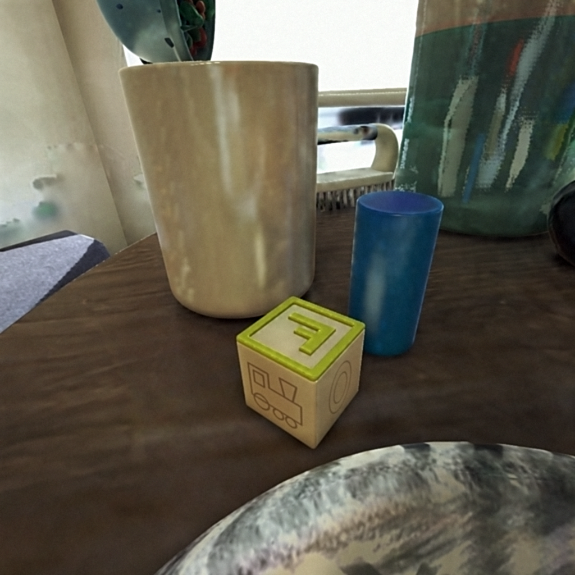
the cream container seen at x=249, y=139 depth (centimeters) = 11.4
the blue cylinder block seen at x=399, y=287 depth from viewpoint (centimeters) = 11.6
range the letter block seen at x=322, y=356 to the dish brush seen at x=384, y=172 (centimeters) = 26.5
more distant of the dish brush seen at x=384, y=172 / the letter block seen at x=322, y=356 = dish brush
point x=553, y=281 vs point x=140, y=247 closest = point x=553, y=281
point x=466, y=127 depth (from camera) (centimeters) = 20.9
the cream container seen at x=249, y=139 ↔ the blue cylinder block seen at x=399, y=287 distance (centimeters) = 7.4
